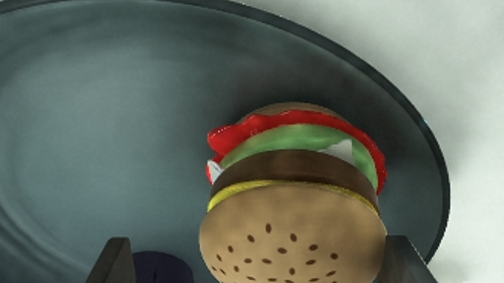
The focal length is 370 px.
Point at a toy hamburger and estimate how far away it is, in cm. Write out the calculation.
Location: (272, 179)
Opposite edges: (209, 198), (379, 213)
Span in pixels = √((379 - 209)² + (213 - 198)²) = 171 px
True span ≈ 5.7 cm
Distance = focal length × true span / span in pixels = 370 × 5.7 / 171 = 12.3 cm
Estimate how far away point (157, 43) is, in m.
0.133
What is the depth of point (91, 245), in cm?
23.0
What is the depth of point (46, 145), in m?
0.170
